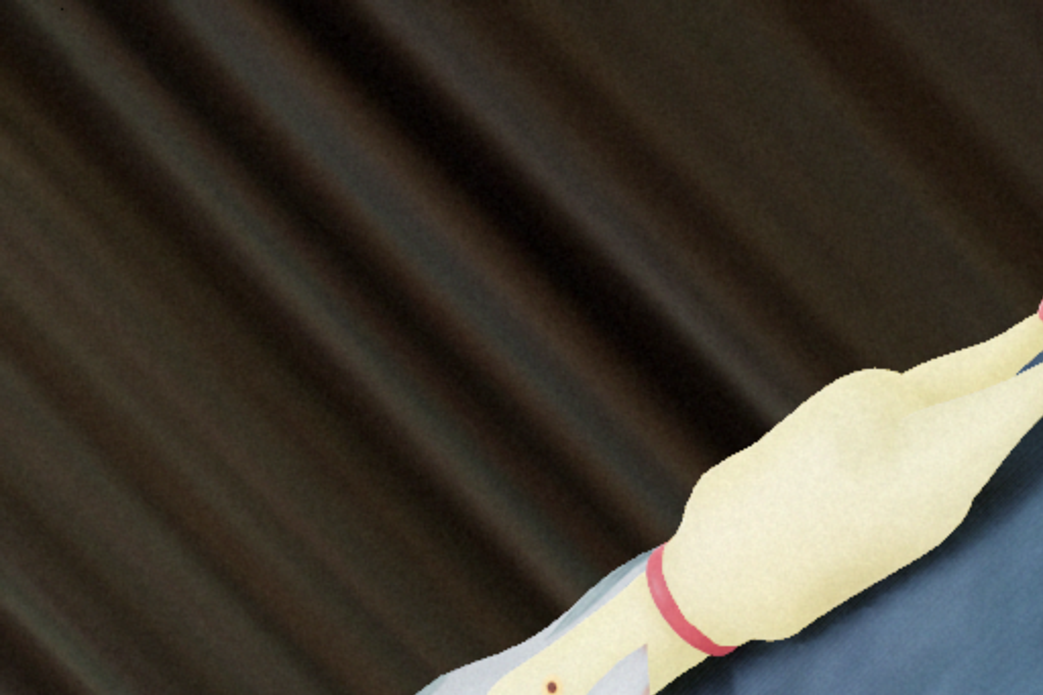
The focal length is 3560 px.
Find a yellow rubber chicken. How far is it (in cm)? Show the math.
Position in the image: (773, 537)
Edge pixels: (743, 450), (843, 601)
Span in pixels = √((843 - 743)² + (601 - 450)²) = 181 px
Actual span ≈ 3.3 cm
Distance = focal length · actual span / span in pixels = 3560 · 3.3 / 181 = 64.9 cm
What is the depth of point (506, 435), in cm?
98.9
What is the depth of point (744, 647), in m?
0.660
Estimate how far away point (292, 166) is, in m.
0.952
